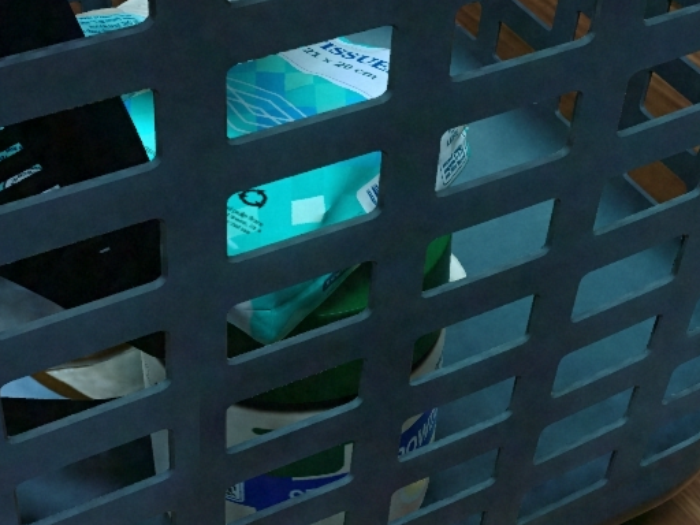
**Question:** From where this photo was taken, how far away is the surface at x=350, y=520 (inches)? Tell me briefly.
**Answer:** About 11.4 inches from the camera.

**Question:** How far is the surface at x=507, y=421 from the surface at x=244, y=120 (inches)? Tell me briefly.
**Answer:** Looks like 3.1 inches.

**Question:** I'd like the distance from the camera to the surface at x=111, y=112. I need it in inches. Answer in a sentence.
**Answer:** I'd estimate 9.2 inches.

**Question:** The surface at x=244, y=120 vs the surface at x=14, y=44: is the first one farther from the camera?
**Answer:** yes

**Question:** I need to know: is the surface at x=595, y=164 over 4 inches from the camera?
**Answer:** yes

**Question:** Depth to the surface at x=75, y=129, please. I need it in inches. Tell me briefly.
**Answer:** Estimated at 8.9 inches.

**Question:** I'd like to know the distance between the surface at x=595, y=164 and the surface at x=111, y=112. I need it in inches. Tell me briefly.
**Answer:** Around 3.2 inches, point to point.

